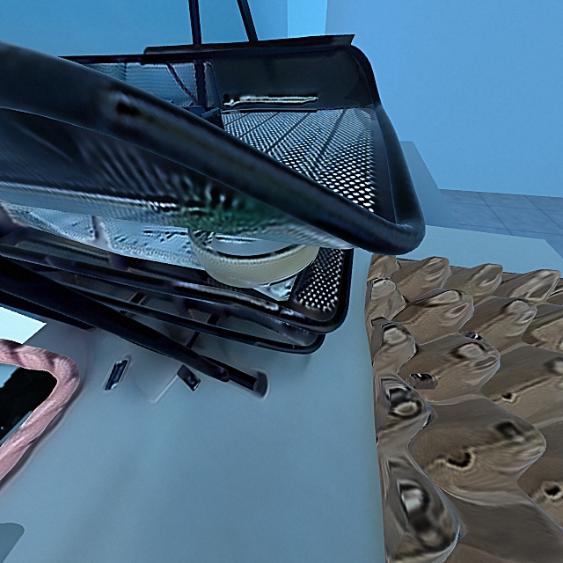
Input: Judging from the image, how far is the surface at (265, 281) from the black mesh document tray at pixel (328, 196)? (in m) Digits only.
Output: 0.075
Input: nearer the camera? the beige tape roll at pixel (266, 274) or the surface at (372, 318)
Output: beige tape roll at pixel (266, 274)
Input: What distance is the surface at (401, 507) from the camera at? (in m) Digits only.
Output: 0.098
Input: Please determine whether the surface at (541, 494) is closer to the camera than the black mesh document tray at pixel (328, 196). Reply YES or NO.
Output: NO
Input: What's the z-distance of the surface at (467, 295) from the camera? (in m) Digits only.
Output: 0.165
